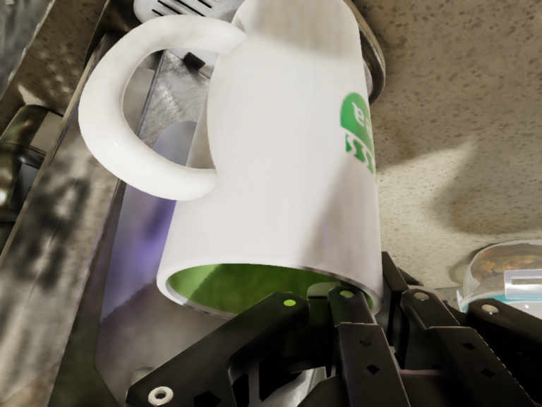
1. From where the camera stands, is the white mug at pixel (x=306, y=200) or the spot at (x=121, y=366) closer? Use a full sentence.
Looking at the white mug at pixel (x=306, y=200) and the spot at (x=121, y=366), the camera sits closer to the white mug at pixel (x=306, y=200).
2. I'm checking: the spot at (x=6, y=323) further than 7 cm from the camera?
yes
